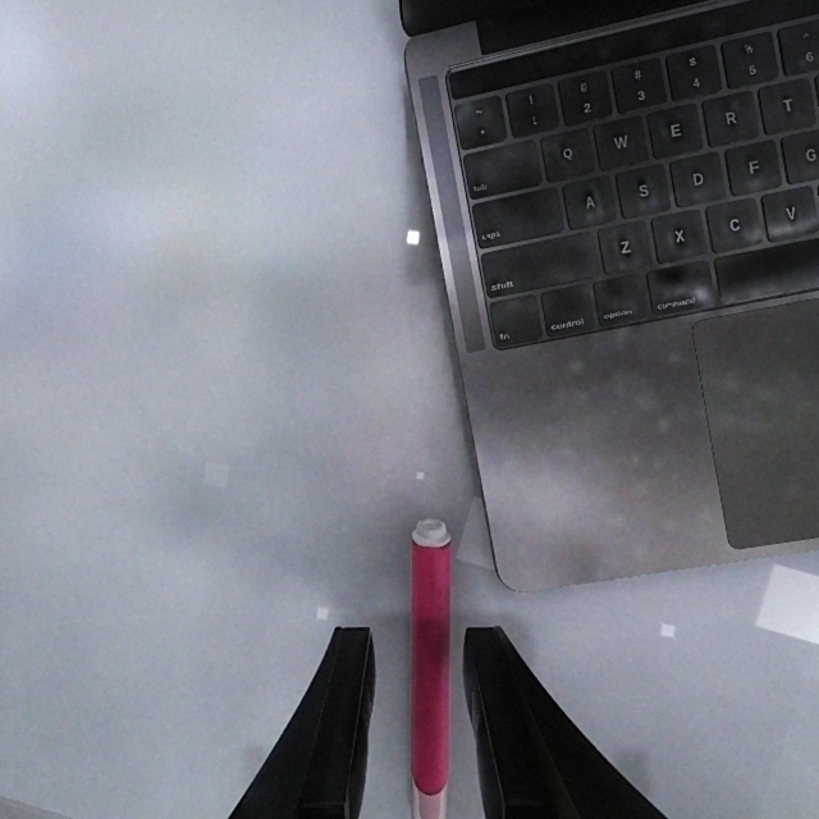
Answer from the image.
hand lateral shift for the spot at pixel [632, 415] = Right by 8 centimeters.
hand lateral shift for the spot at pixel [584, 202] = Right by 6 centimeters.
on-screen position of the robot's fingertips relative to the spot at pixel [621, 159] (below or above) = Below.
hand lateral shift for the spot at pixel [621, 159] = Right by 7 centimeters.
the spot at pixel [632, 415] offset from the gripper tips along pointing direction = 1 centimeter.
